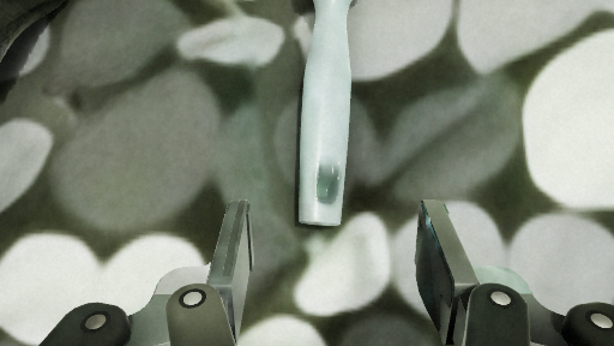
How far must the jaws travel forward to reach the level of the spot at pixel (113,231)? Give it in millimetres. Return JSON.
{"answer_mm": 60}
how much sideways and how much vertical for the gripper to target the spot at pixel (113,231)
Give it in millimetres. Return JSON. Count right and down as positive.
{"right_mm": -102, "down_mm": 50}
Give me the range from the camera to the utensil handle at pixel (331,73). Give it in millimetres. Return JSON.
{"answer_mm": 222}
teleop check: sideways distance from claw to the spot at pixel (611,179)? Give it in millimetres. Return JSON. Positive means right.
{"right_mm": 135}
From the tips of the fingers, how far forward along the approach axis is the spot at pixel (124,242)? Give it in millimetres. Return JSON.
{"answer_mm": 58}
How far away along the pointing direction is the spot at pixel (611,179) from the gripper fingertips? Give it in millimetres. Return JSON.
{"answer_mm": 67}
